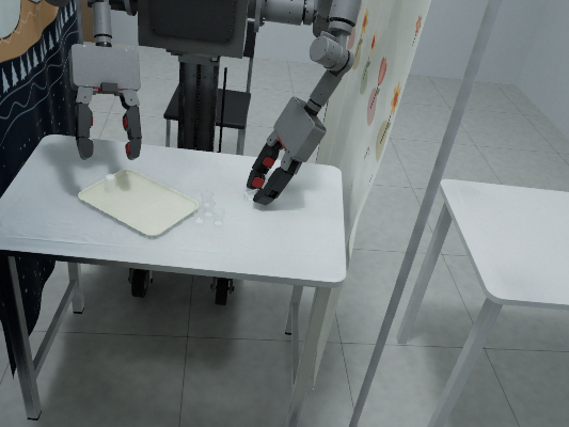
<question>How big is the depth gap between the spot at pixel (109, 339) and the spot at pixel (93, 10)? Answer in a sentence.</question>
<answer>The extra depth of the spot at pixel (109, 339) over the spot at pixel (93, 10) is 1.9 ft.</answer>
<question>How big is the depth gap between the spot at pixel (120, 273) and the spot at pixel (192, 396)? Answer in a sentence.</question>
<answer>The extra depth of the spot at pixel (120, 273) over the spot at pixel (192, 396) is 1.5 ft.</answer>
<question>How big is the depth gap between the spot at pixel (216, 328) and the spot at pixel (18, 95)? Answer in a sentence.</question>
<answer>The extra depth of the spot at pixel (216, 328) over the spot at pixel (18, 95) is 1.9 ft.</answer>
